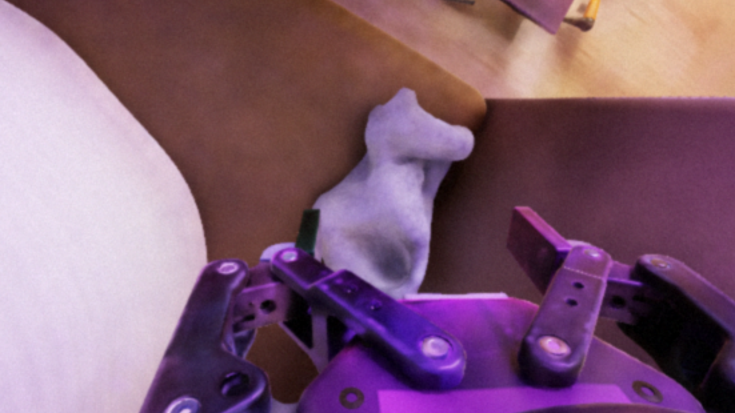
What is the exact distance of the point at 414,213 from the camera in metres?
0.257

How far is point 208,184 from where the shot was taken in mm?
290

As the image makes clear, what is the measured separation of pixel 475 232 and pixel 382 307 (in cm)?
21.8

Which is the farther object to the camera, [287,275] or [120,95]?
[120,95]

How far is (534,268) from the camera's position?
5.66 inches

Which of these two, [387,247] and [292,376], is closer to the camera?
[387,247]

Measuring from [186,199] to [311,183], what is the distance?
104 mm

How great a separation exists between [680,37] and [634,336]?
3.641 ft

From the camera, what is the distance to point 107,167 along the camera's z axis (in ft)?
0.527

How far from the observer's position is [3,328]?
84 millimetres

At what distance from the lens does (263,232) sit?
0.313 m

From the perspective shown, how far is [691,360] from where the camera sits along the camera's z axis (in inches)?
4.03

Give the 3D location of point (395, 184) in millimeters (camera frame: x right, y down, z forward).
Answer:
(20, -17, 270)

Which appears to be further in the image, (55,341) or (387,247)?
(387,247)

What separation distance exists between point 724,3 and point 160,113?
1.261 metres

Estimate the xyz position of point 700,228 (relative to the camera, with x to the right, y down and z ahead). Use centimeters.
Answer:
(14.0, 0.9, 15.5)

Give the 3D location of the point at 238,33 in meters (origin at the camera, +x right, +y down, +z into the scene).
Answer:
(-0.100, -0.133, 0.271)

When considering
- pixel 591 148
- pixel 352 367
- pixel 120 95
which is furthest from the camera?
pixel 120 95

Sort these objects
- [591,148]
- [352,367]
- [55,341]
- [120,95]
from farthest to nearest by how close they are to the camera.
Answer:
[120,95], [591,148], [55,341], [352,367]

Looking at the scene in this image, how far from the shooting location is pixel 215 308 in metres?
0.091

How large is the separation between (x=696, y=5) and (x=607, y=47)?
0.248 meters

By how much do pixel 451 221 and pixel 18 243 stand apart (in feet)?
0.948

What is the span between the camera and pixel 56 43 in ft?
0.647
